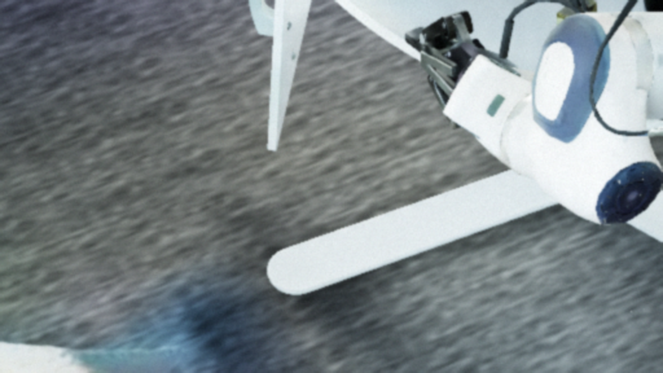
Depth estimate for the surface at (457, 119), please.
6.7 ft
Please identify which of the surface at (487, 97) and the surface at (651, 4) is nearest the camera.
the surface at (487, 97)
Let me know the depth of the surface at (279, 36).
7.0 ft
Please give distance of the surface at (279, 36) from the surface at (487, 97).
0.7 ft
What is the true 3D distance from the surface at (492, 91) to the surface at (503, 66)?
0.1 ft
